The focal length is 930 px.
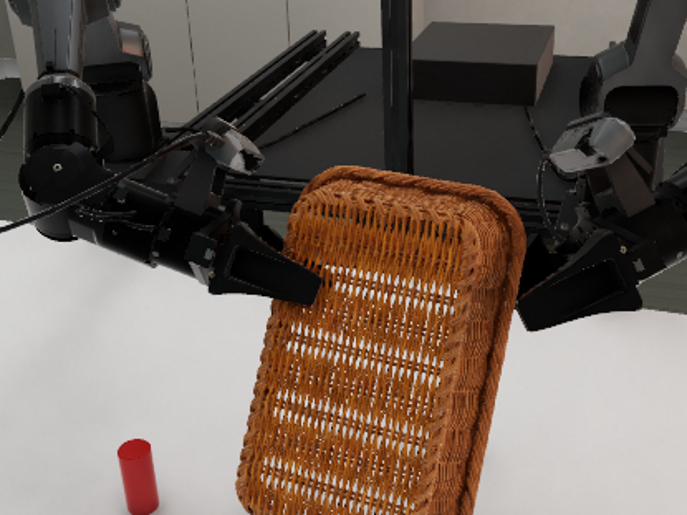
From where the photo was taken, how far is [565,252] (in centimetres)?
70.8

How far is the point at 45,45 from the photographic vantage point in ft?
2.541

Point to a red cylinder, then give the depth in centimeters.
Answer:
[131, 464], 73.7 centimeters

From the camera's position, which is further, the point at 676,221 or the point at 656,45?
the point at 656,45

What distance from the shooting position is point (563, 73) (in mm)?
1639

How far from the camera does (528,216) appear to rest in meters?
1.145

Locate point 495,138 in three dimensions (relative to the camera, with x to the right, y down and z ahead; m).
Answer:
(0.226, -0.177, 1.367)

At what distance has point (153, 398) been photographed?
0.908 m

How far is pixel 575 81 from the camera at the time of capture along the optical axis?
62.74 inches

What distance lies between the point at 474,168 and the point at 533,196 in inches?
4.71

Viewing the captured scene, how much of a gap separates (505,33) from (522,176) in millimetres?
489

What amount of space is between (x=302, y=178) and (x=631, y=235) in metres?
0.712

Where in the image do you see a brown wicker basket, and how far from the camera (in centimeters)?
[447,509], 66.0 centimeters

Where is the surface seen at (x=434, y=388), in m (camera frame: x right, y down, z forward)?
(0.062, 0.089, 0.633)

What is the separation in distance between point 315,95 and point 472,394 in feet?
3.301

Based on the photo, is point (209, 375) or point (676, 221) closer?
point (676, 221)

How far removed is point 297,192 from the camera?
1233mm

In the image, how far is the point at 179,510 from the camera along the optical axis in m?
0.767

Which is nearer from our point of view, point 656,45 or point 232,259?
point 232,259
